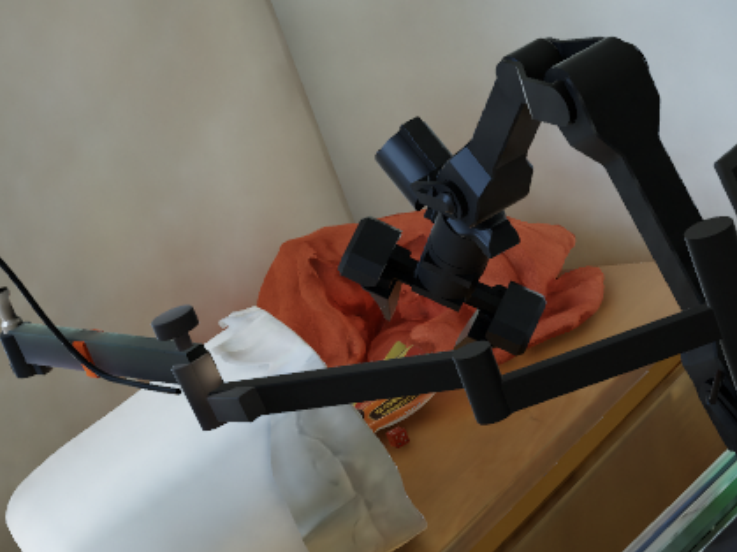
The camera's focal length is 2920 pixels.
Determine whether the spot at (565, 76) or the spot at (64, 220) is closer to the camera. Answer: The spot at (565, 76)
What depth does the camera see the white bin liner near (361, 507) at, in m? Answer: About 2.48 metres
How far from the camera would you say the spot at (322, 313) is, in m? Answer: About 2.95 metres
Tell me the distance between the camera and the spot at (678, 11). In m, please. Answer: About 2.92 metres
